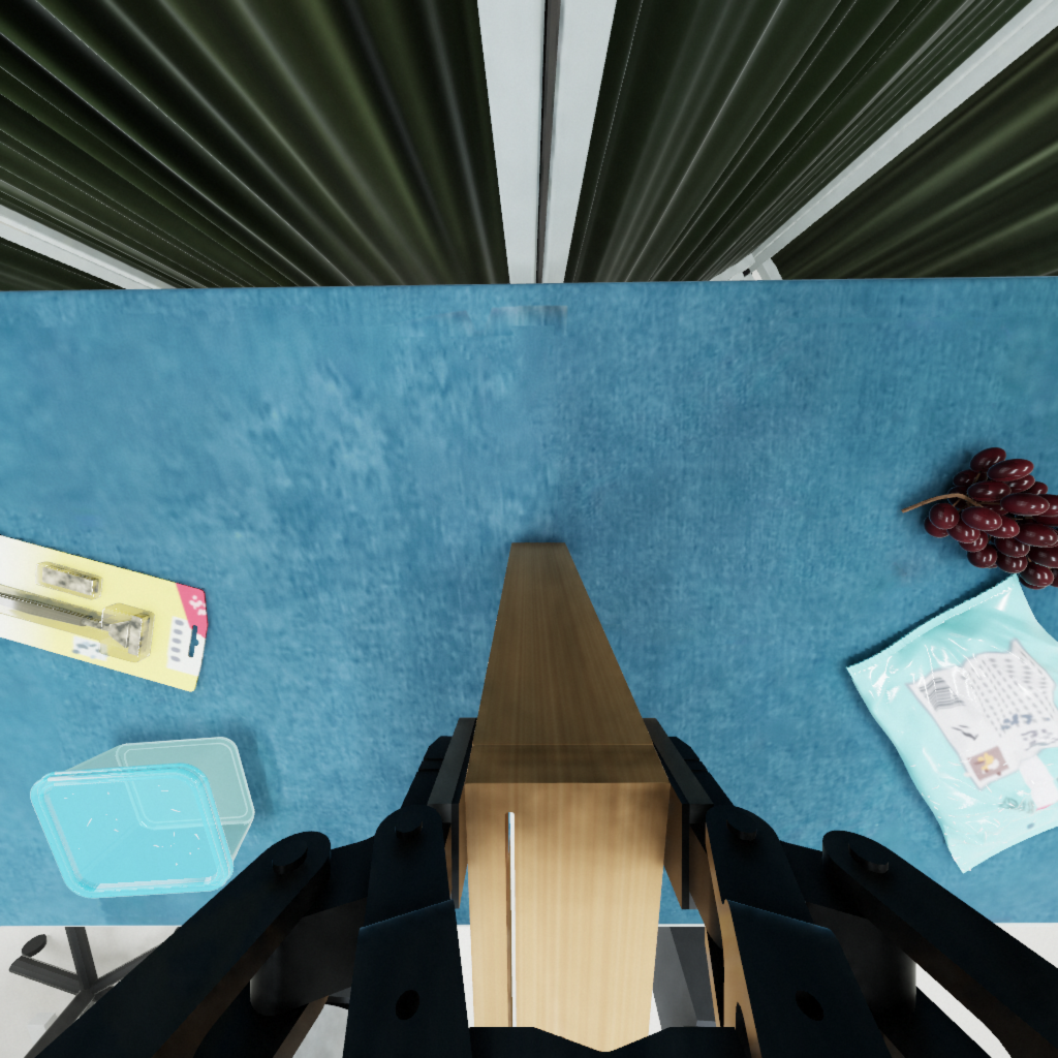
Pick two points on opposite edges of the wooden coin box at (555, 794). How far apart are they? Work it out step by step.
Actual size ~ 4.6 cm
Edge pixels: (465, 786), (668, 804)
Apparent size = sqrt((668 - 465)**2 + (804 - 786)**2) = 204 px
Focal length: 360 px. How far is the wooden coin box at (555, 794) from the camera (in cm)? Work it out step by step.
Distance from the camera = focal length * actual size / apparent size = 360 * 4.6 / 204 = 8.1 cm
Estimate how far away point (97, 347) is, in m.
0.281
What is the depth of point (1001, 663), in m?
0.296
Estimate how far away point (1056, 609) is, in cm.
31.9
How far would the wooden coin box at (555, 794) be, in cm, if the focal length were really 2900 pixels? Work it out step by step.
Distance from the camera = focal length * actual size / apparent size = 2900 * 4.6 / 204 = 65.4 cm
